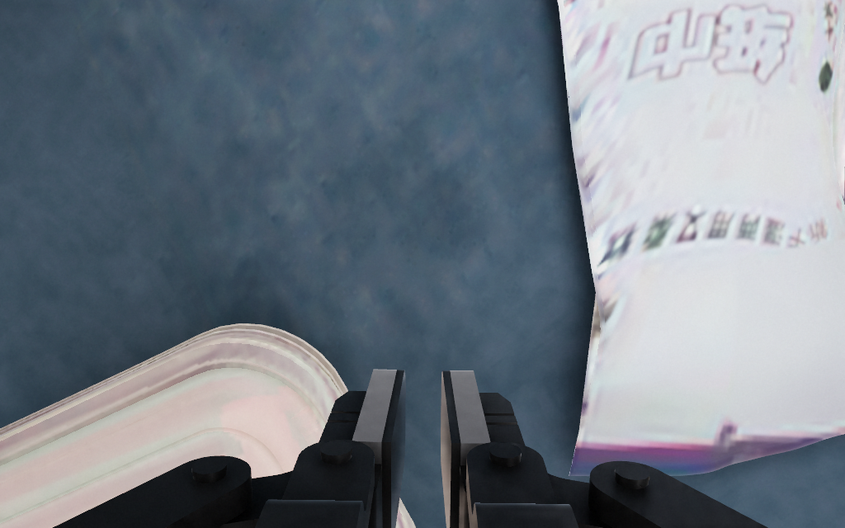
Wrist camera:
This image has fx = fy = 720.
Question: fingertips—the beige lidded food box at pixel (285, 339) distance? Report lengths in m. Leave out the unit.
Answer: 0.109

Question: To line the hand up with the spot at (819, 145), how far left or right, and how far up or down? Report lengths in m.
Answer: right: 0.133, then up: 0.052

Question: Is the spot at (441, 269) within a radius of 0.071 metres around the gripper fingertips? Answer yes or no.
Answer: No

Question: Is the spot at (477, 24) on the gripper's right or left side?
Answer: right

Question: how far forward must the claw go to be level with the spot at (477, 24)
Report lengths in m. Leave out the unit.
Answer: 0.144

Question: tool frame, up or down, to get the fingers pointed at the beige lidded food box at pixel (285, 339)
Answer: down

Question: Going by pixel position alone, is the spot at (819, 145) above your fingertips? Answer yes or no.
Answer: Yes

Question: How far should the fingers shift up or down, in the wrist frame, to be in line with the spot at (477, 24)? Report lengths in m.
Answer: up: 0.095

